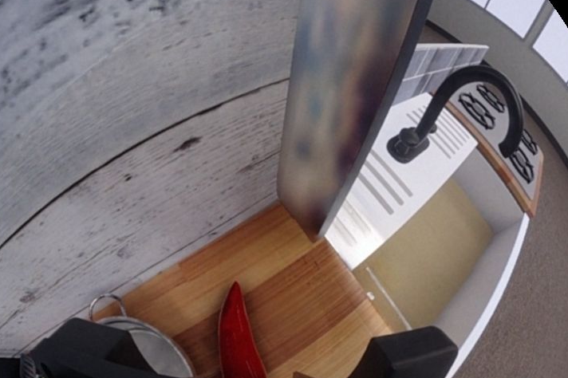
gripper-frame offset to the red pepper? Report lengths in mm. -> left 13 mm, up 23 mm, forward 12 mm
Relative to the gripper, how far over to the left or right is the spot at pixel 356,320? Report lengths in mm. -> right 76 mm
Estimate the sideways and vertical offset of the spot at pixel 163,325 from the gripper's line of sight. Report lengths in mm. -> left 72 mm, up 13 mm
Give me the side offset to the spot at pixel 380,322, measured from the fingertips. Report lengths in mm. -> right 97 mm
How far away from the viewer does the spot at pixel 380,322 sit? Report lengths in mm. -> ~164 mm
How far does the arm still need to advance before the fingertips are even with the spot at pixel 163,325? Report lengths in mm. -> ~32 mm
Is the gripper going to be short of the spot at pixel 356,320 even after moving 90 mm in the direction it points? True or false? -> false
